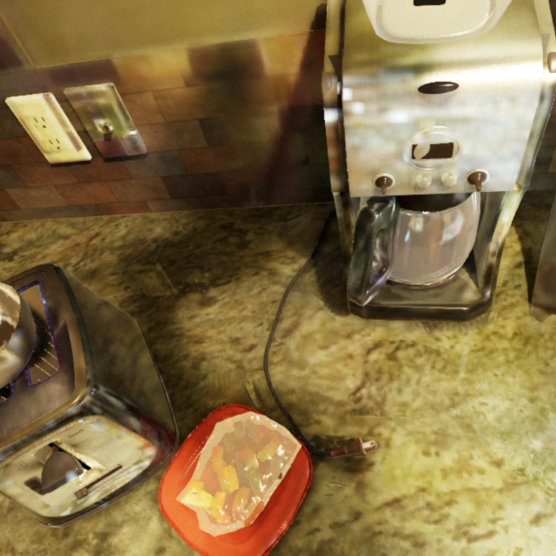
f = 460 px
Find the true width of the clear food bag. 9.6 cm
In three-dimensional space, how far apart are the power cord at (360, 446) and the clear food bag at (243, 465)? 13.3 cm
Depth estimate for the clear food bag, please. 52.3 cm
